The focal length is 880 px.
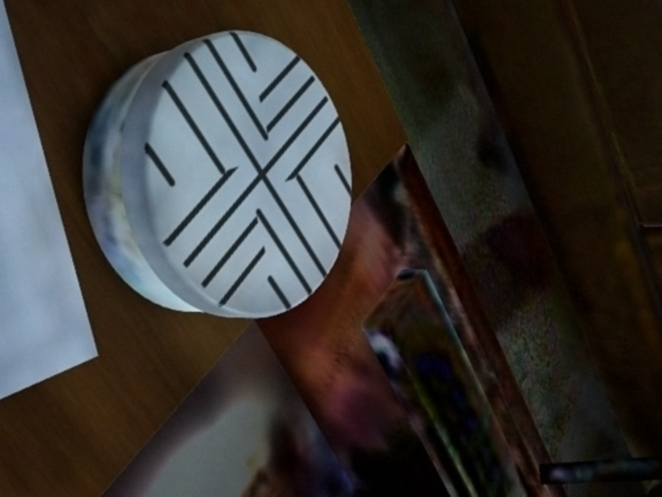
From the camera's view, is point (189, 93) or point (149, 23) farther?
point (149, 23)

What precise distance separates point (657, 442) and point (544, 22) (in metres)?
0.65

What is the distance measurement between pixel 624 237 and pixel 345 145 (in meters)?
0.77

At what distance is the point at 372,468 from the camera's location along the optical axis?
2.194ft

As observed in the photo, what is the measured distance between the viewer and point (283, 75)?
337 mm

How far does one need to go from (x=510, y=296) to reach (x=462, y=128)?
0.894 feet

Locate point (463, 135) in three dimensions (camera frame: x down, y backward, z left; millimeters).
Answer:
(-161, -1256, -188)

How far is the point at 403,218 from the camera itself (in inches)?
18.88

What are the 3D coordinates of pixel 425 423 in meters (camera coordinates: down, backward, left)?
(0.100, -0.503, -0.054)

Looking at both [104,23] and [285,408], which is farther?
[285,408]

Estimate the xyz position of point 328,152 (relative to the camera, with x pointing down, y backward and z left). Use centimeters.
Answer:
(-3.9, -35.6, 0.1)

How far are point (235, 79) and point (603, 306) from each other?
0.91 m

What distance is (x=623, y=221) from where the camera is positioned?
1034 millimetres

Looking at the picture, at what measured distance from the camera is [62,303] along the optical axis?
30.7cm

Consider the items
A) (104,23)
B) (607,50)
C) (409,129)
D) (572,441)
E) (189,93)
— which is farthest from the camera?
(572,441)

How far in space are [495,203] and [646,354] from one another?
12.31 inches

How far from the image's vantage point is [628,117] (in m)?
0.94

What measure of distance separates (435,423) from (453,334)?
0.05m

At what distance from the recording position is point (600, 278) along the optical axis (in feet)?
3.63

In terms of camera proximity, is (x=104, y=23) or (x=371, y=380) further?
(x=371, y=380)

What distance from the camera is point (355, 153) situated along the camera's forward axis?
16.96 inches

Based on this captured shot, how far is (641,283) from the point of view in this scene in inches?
42.45

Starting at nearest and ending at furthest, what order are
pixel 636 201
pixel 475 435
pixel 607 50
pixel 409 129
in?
pixel 475 435 → pixel 607 50 → pixel 636 201 → pixel 409 129
